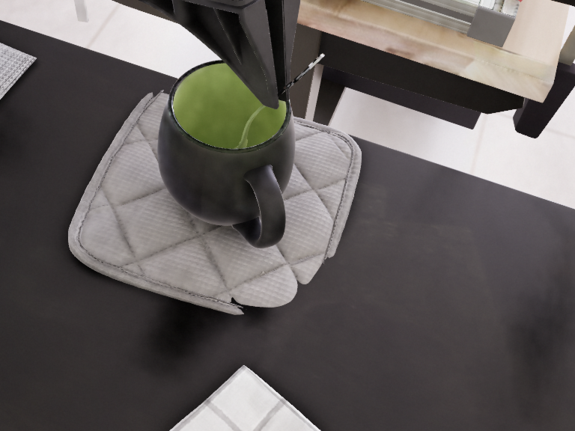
> From where this photo was taken, how far away is the point at 156,329?
A: 55.3 centimeters B: 29.9 centimeters
A
> Seen from the camera, which is farther off, the point at 381,307 or the point at 224,154?
A: the point at 224,154 B: the point at 381,307
B
> Please estimate how far the point at 224,154 lies from the point at 156,329.
A: 27.5 centimeters B: 51.9 centimeters C: 14.6 centimeters D: 7.7 centimeters
C
> depth of the point at 525,399
A: 221.7 centimeters B: 444.0 centimeters C: 110.7 centimeters D: 55.3 centimeters
D
